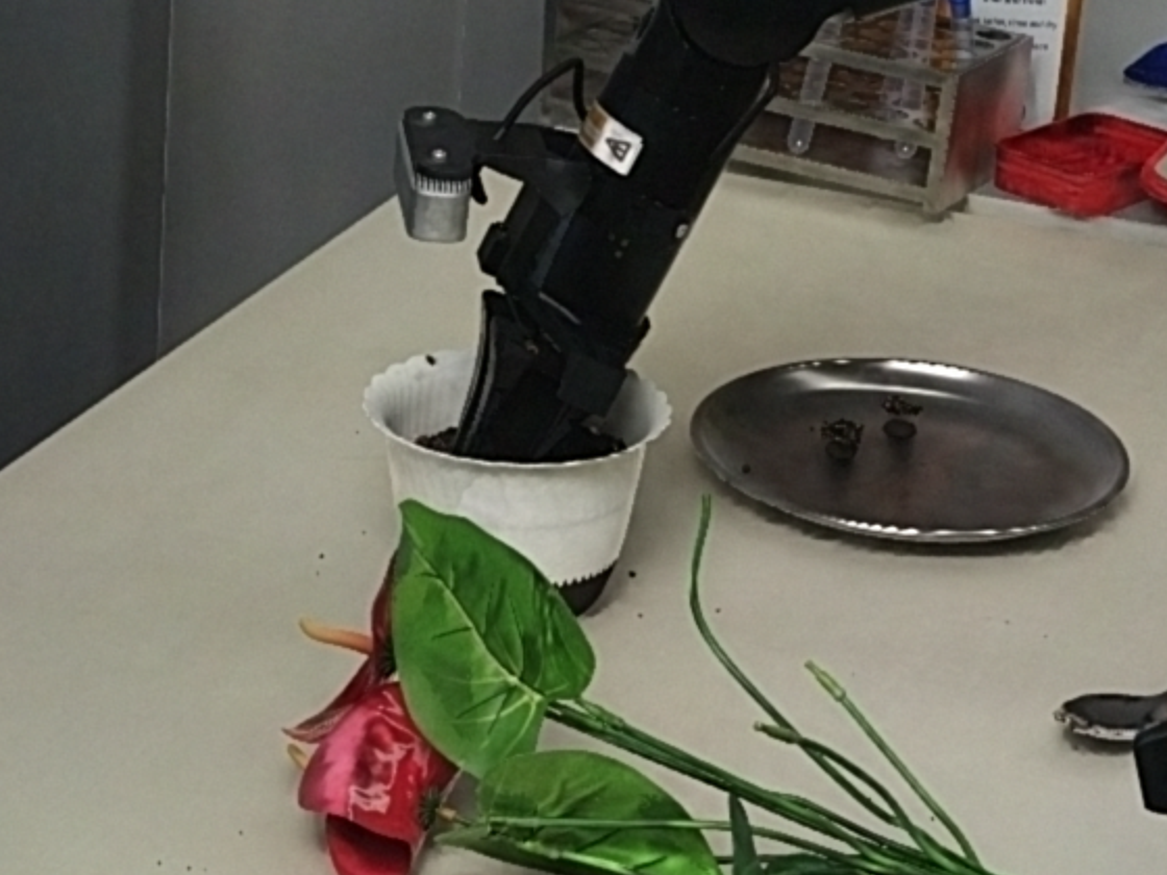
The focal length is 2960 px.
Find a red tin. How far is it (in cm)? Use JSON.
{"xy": [1086, 173], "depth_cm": 169.3}
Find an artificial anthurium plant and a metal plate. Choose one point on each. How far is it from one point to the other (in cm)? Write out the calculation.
Artificial anthurium plant: at (444, 642), depth ≈ 100.6 cm
Metal plate: at (1005, 484), depth ≈ 135.7 cm
Gap in the image plane ≈ 22.6 cm
Depth gap = 135.7 - 100.6 = 35.1 cm
Straight-line distance = √(gap in the image plane² + depth gap²) = √(22.6² + 35.1²) = 41.7 cm
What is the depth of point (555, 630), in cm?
97.5
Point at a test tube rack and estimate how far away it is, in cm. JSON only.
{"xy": [849, 151], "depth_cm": 174.4}
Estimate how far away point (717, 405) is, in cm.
138.6
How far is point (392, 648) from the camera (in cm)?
104.4
